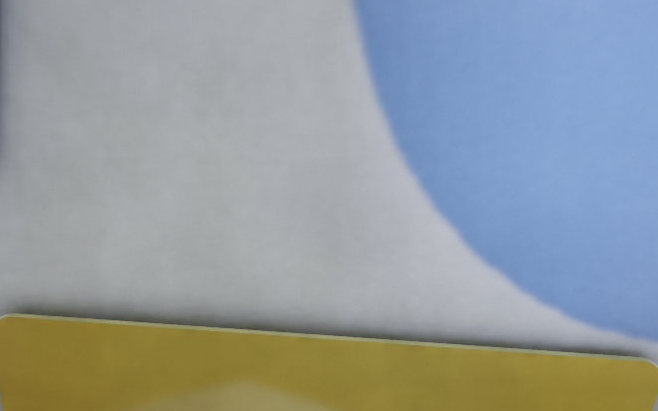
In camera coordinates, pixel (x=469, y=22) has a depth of 3.1 inches.
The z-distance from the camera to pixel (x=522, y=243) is 3.6 inches.
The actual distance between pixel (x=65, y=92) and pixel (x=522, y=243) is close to 2.2 inches.
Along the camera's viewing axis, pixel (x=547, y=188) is 3.5 inches out.
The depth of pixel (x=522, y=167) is 3.4 inches.
